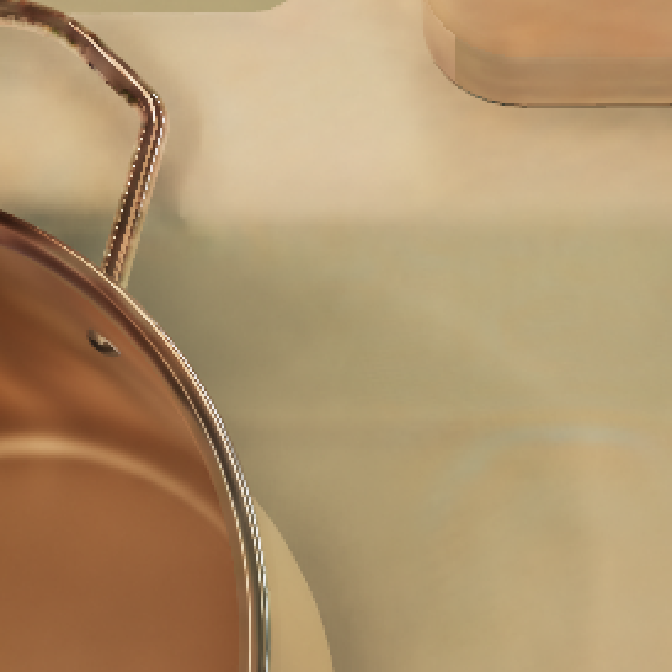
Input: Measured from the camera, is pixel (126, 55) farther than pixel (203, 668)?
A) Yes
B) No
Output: B) No
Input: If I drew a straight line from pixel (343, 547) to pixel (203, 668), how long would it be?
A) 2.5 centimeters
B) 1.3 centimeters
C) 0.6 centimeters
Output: A) 2.5 centimeters
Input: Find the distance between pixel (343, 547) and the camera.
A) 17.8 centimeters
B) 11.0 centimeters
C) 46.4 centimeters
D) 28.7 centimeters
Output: A) 17.8 centimeters
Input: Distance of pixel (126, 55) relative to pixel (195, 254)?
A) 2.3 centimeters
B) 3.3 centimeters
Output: A) 2.3 centimeters
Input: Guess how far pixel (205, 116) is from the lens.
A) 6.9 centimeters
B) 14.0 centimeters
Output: B) 14.0 centimeters
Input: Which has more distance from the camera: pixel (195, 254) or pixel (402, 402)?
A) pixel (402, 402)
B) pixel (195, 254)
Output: A) pixel (402, 402)
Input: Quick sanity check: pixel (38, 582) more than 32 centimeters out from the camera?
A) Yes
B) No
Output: B) No
